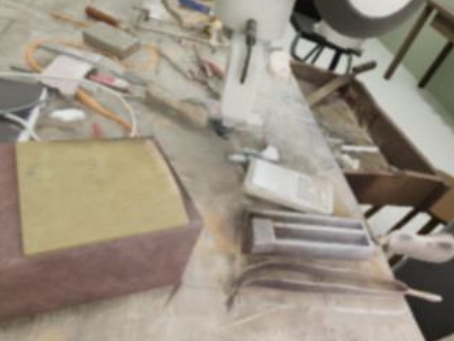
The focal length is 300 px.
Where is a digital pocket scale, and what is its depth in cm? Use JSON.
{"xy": [316, 203], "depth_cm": 39.8}
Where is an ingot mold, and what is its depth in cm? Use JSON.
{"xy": [317, 238], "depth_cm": 37.0}
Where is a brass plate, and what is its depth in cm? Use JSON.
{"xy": [112, 176], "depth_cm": 24.4}
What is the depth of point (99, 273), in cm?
22.5
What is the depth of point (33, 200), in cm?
21.0
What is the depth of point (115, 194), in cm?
23.3
